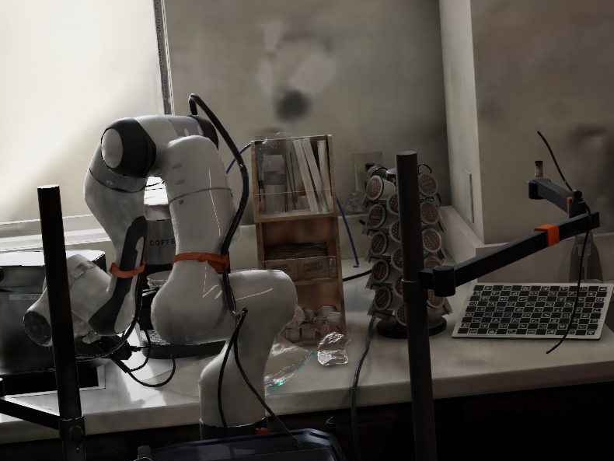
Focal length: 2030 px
### Depth to pixel (565, 97), please. [m] Answer in a sentence.
From the lens, pixel (565, 97) is about 4.41m away.

### whats closer to the camera pixel (552, 338) or pixel (418, 384)
Answer in a sentence.
Of the two, pixel (552, 338) and pixel (418, 384), the one nearest the camera is pixel (418, 384).

### Taking 7m as the threshold, is pixel (129, 410) beyond it from the camera?
no

### What's the z-distance of pixel (510, 420) from the camera? [m] Answer in a sentence.
By my estimate, pixel (510, 420) is 3.91m from the camera.

### does the camera sit more than 3.2m from pixel (375, 178)
yes

### distance camera pixel (411, 155)
[m] Answer in a sentence.
Pixel (411, 155) appears at a camera distance of 3.16m.

